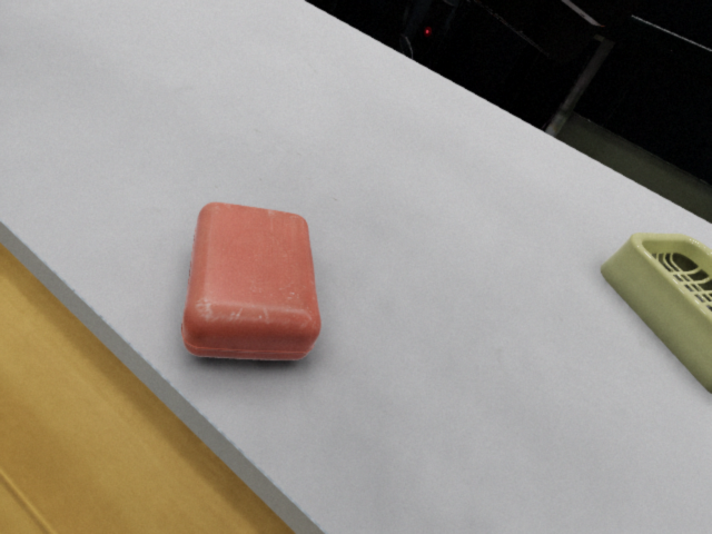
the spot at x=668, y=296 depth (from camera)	0.293 m
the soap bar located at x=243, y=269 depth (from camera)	0.190 m
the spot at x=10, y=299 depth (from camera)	0.203 m
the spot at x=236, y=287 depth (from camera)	0.182 m
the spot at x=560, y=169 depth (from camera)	0.462 m
